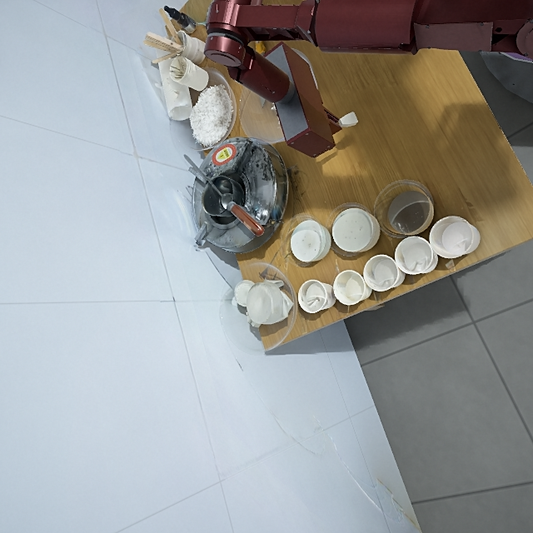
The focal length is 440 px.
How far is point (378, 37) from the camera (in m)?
0.451
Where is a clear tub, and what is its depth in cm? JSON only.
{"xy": [352, 236], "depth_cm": 81.7}
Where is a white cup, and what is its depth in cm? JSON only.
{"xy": [380, 266], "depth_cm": 80.5}
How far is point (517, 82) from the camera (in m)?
1.000
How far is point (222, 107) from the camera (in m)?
1.049
